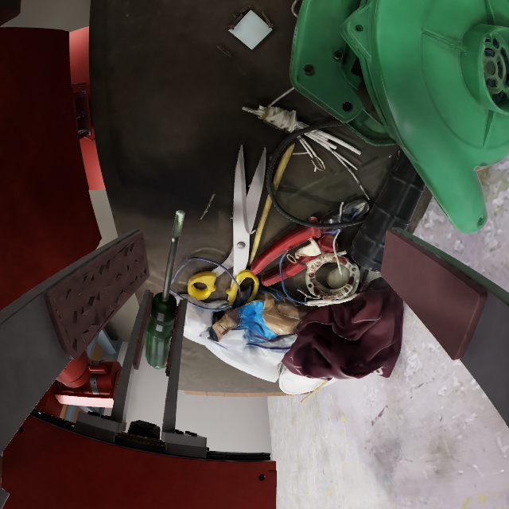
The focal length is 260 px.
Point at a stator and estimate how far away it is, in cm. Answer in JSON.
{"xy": [347, 278], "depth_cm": 37.5}
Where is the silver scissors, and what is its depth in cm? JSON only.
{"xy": [247, 214], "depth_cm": 33.9}
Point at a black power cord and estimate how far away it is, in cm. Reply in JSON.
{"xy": [331, 122], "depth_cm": 26.1}
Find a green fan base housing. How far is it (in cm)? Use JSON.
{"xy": [327, 50], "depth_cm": 15.5}
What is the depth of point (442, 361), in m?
0.262
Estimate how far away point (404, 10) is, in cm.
7.9
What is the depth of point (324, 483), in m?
0.537
